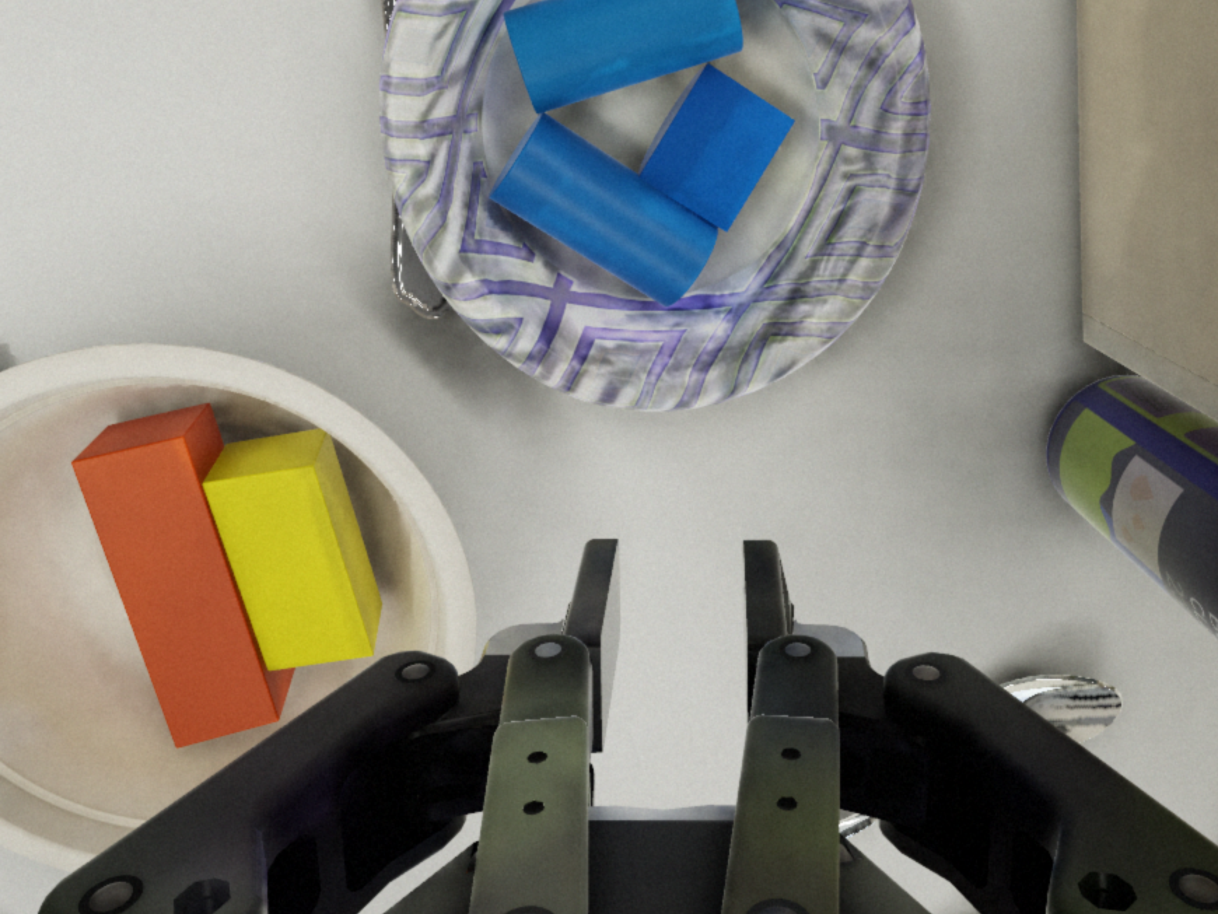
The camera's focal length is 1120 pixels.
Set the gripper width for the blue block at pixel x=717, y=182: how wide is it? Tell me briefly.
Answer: Maybe 3.2 cm.
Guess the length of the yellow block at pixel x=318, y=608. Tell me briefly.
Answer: I'd put the yellow block at pixel x=318, y=608 at 6.7 cm.
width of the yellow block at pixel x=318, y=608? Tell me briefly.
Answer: About 3.6 cm, judging by the image.
